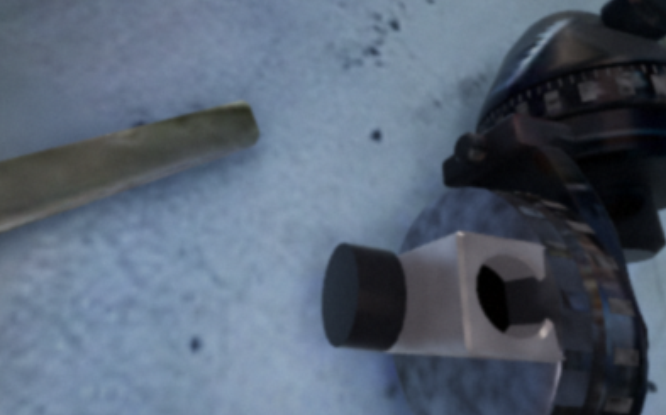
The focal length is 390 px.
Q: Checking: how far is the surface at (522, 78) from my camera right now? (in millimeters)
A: About 85 mm.
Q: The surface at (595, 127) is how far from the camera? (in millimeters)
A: About 75 mm.
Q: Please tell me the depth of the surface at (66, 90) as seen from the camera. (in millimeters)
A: About 71 mm.
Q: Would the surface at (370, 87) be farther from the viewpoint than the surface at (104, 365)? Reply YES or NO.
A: YES.
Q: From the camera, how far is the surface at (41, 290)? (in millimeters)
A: About 62 mm.
